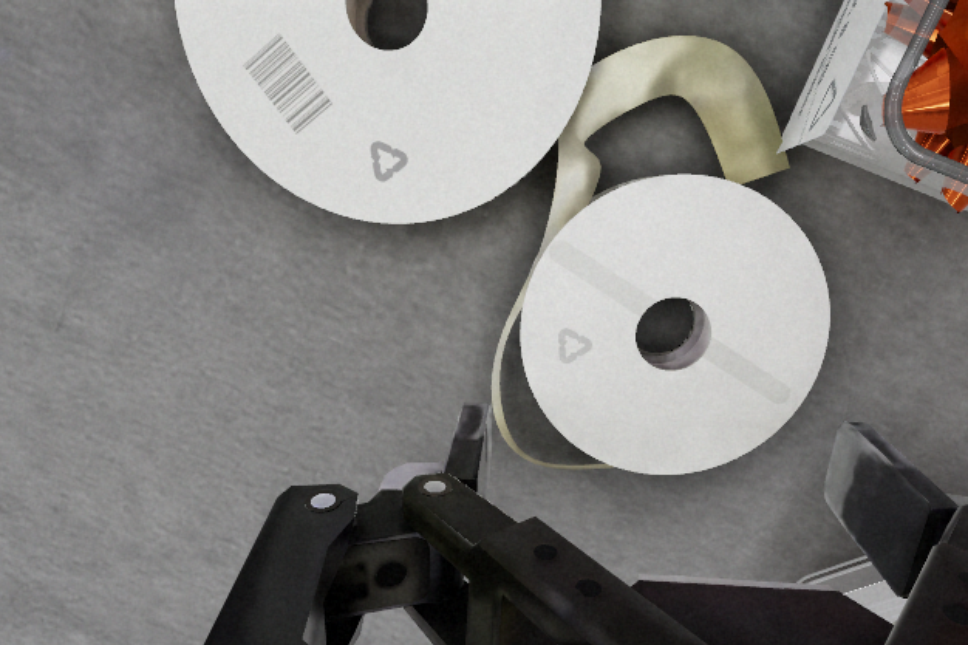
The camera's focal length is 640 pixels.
- Is the white spool at x=724, y=231's width bigger than 4 centimeters? Write 1 for yes and 0 for no.
- 1
- What's the depth to the white spool at x=724, y=231? Reply in plain English.
- About 16.3 centimeters from the camera.
- How long is the white spool at x=724, y=231? Reply in plain English.
- Best guess, 11.0 centimeters.
